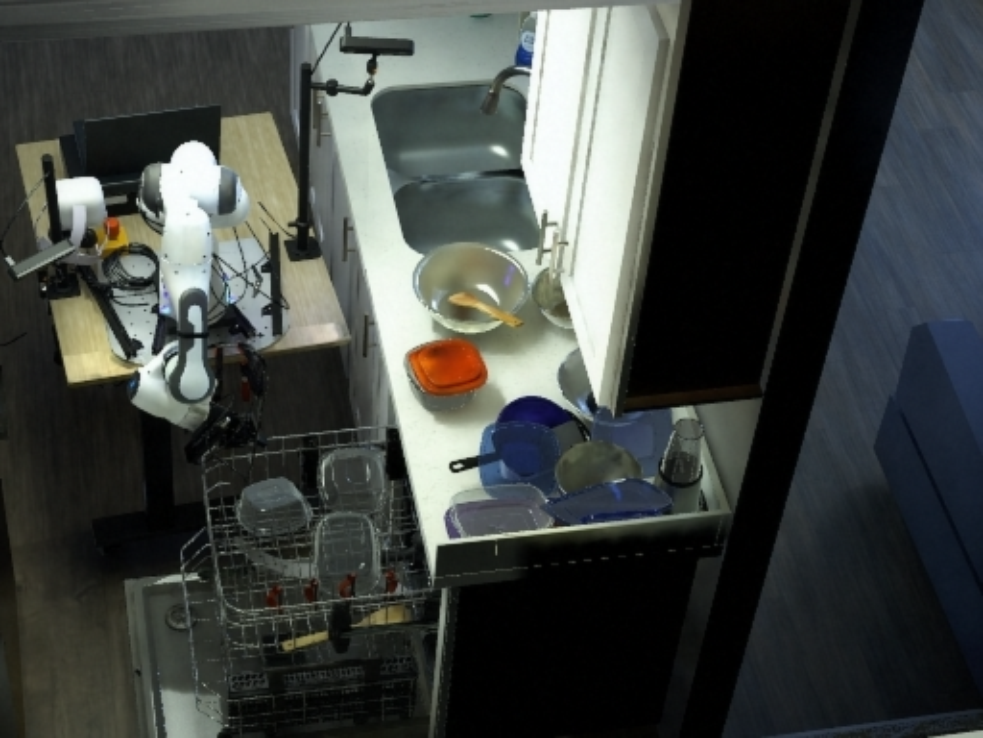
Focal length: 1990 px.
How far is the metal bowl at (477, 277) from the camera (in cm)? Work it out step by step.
Actual span ≈ 28.0 cm
Edge pixels: (413, 287), (529, 287)
Span in pixels = 529 − 413 = 116 px
Depth = focal length × actual span / span in pixels = 1990 × 28.0 / 116 = 480.3 cm
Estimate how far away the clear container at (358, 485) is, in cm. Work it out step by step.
Actual span ≈ 17.0 cm
Edge pixels: (317, 480), (387, 480)
Span in pixels = 387 − 317 = 70 px
Depth = focal length × actual span / span in pixels = 1990 × 17.0 / 70 = 483.3 cm
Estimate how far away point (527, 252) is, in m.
5.02
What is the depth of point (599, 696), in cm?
487.5
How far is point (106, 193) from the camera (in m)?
5.13
